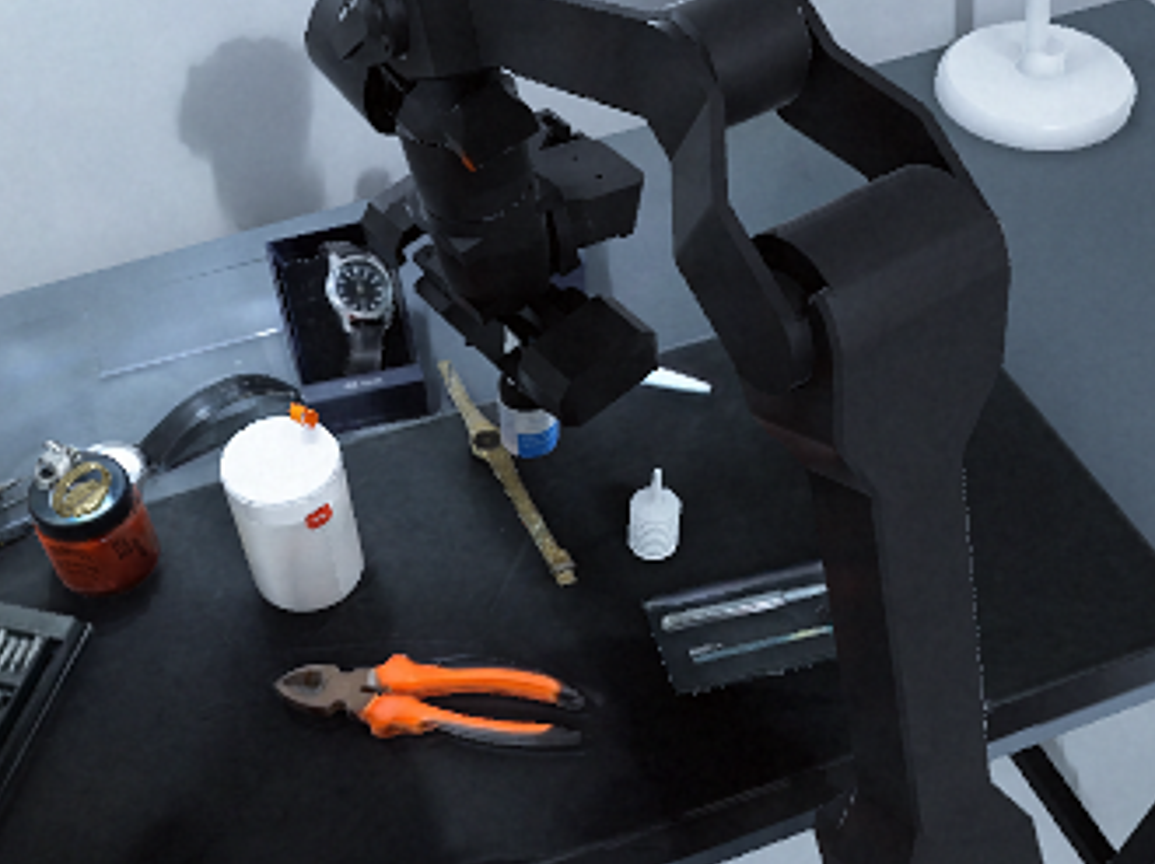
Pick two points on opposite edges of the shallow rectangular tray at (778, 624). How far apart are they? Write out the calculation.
Physical size ≈ 9.3 cm
Edge pixels: (658, 648), (815, 612)
Size in the image = √((815 − 658)² + (648 − 612)²) = 161 px
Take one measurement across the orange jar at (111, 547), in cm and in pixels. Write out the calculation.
Physical size ≈ 5.8 cm
Edge pixels: (56, 569), (153, 531)
Size in the image = √((153 − 56)² + (569 − 531)²) = 104 px
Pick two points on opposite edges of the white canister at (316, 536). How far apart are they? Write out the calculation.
Physical size ≈ 6.3 cm
Edge pixels: (245, 552), (356, 528)
Size in the image = √((356 − 245)² + (552 − 528)²) = 114 px
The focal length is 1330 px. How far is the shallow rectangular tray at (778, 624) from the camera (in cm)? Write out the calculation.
Depth = focal length × physical size ÷ size in the image = 1330 × 9.3 ÷ 161 = 76.8 cm
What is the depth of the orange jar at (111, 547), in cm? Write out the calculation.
Depth = focal length × physical size ÷ size in the image = 1330 × 5.8 ÷ 104 = 74.2 cm
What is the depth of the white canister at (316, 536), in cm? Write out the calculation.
Depth = focal length × physical size ÷ size in the image = 1330 × 6.3 ÷ 114 = 73.5 cm
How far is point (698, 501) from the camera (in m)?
0.81
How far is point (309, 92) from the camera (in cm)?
91.9
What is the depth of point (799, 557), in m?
0.78
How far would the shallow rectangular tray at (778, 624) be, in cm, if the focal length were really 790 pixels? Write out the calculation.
Depth = focal length × physical size ÷ size in the image = 790 × 9.3 ÷ 161 = 45.6 cm
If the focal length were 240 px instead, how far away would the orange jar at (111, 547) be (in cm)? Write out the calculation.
Depth = focal length × physical size ÷ size in the image = 240 × 5.8 ÷ 104 = 13.4 cm
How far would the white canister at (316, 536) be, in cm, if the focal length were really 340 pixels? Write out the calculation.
Depth = focal length × physical size ÷ size in the image = 340 × 6.3 ÷ 114 = 18.8 cm
